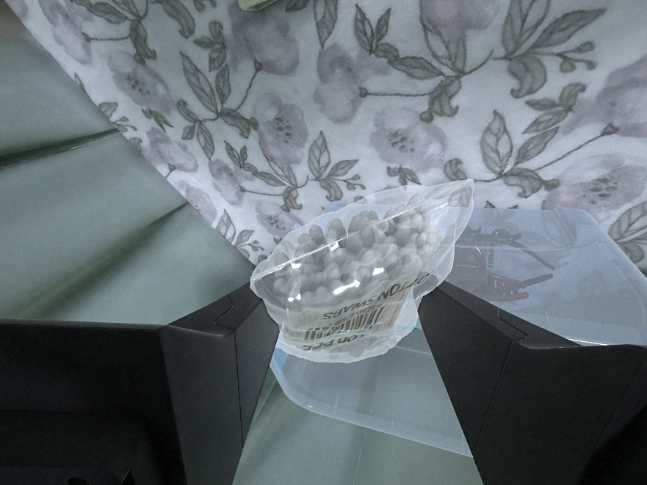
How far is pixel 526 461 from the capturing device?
0.058 m

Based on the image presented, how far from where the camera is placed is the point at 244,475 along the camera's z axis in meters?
0.351

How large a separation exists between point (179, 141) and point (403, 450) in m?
0.530

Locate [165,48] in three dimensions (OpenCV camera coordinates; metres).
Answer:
(-0.157, -0.196, 0.278)

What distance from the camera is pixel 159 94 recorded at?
12.39 inches

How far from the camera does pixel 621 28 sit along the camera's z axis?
0.565 ft

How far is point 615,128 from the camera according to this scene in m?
0.207

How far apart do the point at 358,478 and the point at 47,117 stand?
0.617 meters

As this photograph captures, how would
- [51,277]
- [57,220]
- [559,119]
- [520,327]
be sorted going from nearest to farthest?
[520,327] → [559,119] → [51,277] → [57,220]

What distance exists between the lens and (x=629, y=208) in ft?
0.785

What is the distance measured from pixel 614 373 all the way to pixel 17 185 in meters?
0.392

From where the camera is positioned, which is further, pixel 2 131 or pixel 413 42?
pixel 2 131

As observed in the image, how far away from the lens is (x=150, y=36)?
275mm

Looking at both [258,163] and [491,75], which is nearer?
[491,75]

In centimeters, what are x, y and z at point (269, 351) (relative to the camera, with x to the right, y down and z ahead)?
(-1.7, 3.3, 8.9)

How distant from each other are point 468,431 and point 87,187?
383 mm

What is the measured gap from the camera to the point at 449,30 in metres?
0.200

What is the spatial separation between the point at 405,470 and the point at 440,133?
1.469ft

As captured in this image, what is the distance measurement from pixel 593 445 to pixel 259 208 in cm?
37.0

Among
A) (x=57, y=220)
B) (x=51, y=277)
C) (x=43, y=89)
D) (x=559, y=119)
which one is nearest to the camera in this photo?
(x=559, y=119)

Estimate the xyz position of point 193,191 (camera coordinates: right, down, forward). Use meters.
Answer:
(-0.174, -0.070, 0.381)

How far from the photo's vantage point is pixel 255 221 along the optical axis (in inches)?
15.69

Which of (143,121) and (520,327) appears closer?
(520,327)
